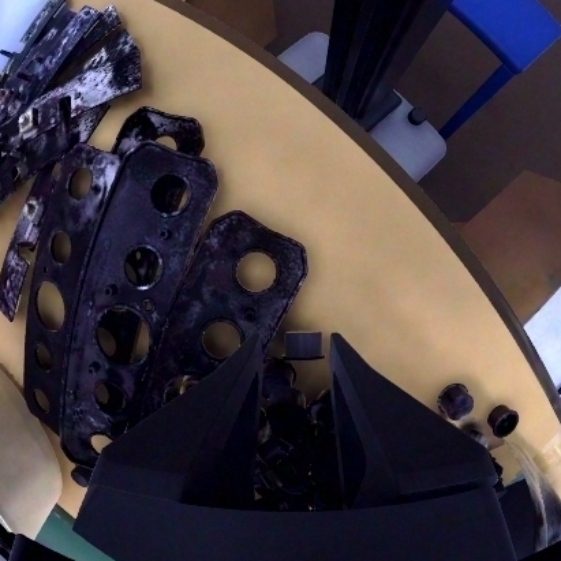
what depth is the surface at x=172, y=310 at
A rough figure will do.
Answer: Approx. 0.14 m.
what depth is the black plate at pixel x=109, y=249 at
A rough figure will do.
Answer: Approx. 0.13 m.
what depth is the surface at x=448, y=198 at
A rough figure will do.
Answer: Approx. 0.82 m.
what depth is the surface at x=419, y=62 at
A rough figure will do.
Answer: Approx. 0.76 m.
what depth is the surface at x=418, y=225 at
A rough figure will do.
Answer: Approx. 0.14 m.
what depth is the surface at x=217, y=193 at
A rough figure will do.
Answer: Approx. 0.14 m.
